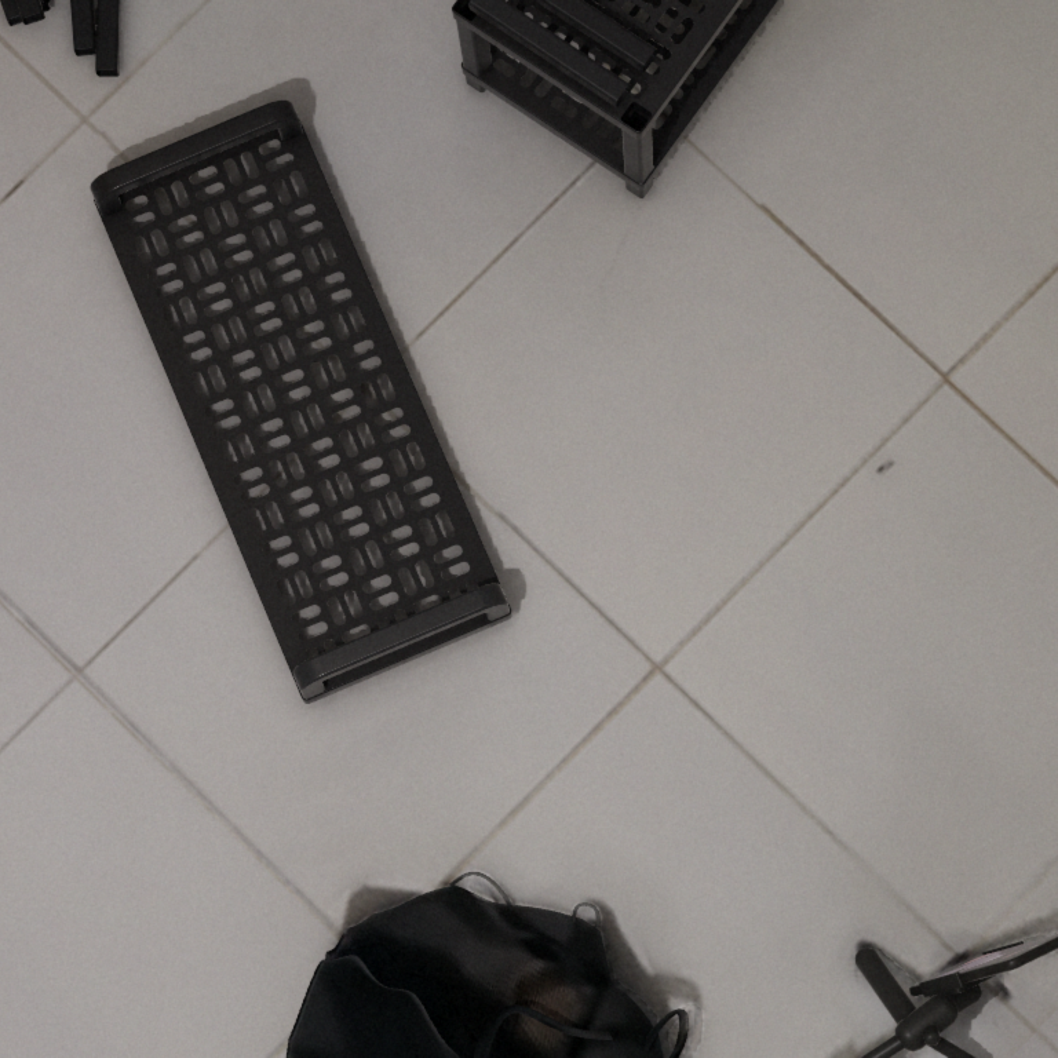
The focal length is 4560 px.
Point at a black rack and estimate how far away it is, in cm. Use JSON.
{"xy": [672, 66], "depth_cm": 429.9}
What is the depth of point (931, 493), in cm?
442.8
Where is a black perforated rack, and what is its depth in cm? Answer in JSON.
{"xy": [351, 664], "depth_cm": 433.0}
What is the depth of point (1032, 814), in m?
4.357
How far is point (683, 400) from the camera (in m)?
4.466
